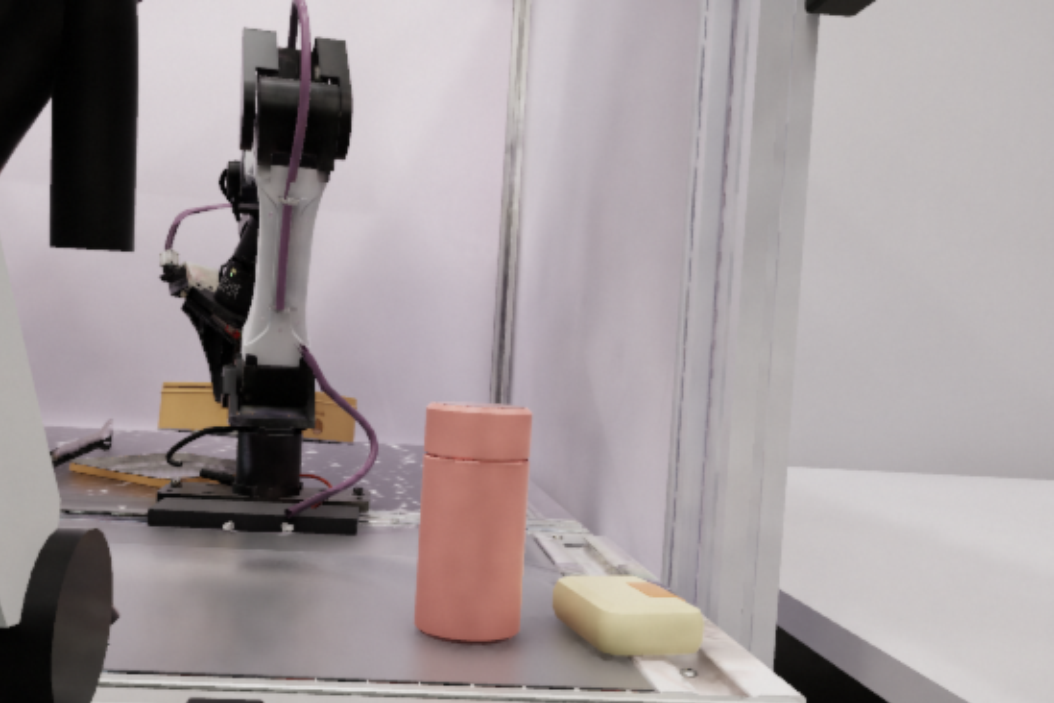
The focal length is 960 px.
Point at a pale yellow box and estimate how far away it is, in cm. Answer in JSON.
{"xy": [621, 607], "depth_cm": 52.4}
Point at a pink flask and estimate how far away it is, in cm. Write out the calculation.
Position in the image: (486, 552)
Edge pixels: (465, 643), (476, 461)
Size in pixels = sqrt((476 - 465)^2 + (643 - 461)^2) = 182 px
Actual size ≈ 10.1 cm
Depth = focal length * actual size / size in pixels = 960 * 10.1 / 182 = 53.3 cm
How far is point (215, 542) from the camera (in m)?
0.775
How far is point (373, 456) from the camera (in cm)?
96.1
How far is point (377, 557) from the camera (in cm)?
75.1
